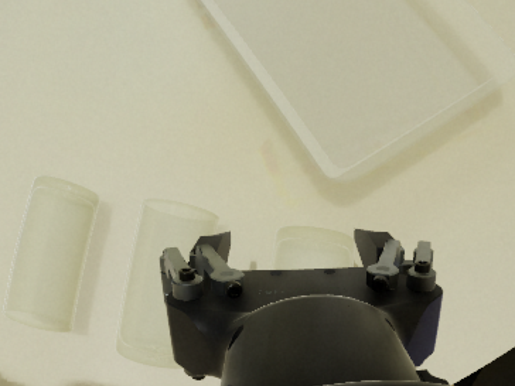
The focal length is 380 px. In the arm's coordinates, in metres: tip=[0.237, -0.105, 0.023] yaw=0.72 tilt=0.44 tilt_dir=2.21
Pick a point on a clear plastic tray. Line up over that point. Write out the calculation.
Clear plastic tray: at (415, 40)
Spot straight below the gripper: (288, 241)
Error right in the picture: about 0.153 m
Error up in the picture: about 0.225 m
Picture right, in the arm's axes = (cos(yaw), sin(yaw)) = (cos(0.72), sin(0.72)) = (0.752, 0.659)
Picture up, in the arm's axes = (-sin(yaw), cos(yaw)) = (-0.659, 0.752)
Move = error right * picture right + error up * picture up = 0.153 * (0.752, 0.659) + 0.225 * (-0.659, 0.752) = (-0.033, 0.270) m
New position = tip + move = (0.237, -0.105) + (-0.033, 0.270) = (0.204, 0.165) m
Distance to move = sqrt((-0.033)^2 + 0.270^2) = 0.272 m
Lined up already (within 0.02 m)? 0.272 >= 0.02, so no
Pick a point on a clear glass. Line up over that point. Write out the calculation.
Clear glass: at (65, 207)
Spot straight below the gripper: (288, 241)
Error right in the picture: about -0.170 m
Error up in the picture: about 0.024 m
Picture right, in the arm's axes = (cos(yaw), sin(yaw)) = (cos(0.72), sin(0.72)) = (0.752, 0.659)
Picture up, in the arm's axes = (-sin(yaw), cos(yaw)) = (-0.659, 0.752)
Move = error right * picture right + error up * picture up = -0.170 * (0.752, 0.659) + 0.024 * (-0.659, 0.752) = (-0.144, -0.094) m
New position = tip + move = (0.237, -0.105) + (-0.144, -0.094) = (0.093, -0.199) m
Distance to move = sqrt((-0.144)^2 + (-0.094)^2) = 0.172 m
Lined up already (within 0.02 m)? 0.172 >= 0.02, so no
